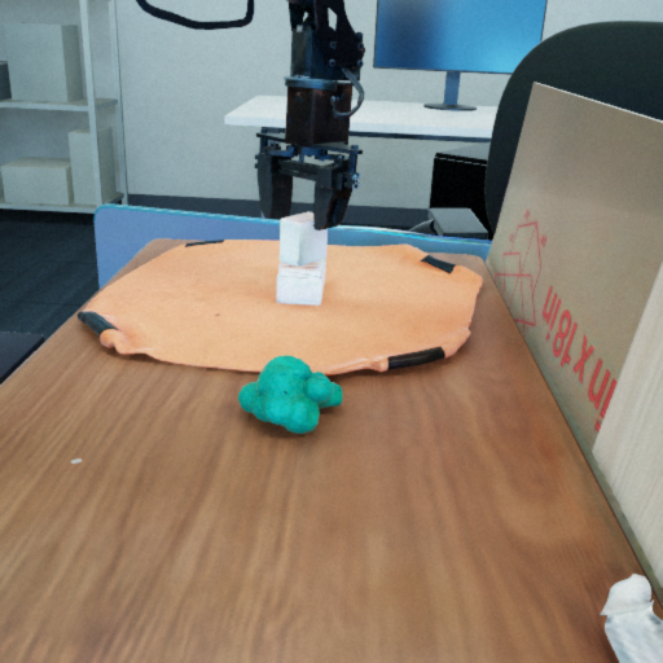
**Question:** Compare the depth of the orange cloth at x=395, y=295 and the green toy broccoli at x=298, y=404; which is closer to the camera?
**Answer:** the green toy broccoli

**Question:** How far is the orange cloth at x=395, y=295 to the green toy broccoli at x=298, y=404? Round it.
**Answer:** approx. 24 cm

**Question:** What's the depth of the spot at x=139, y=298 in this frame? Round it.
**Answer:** approx. 58 cm

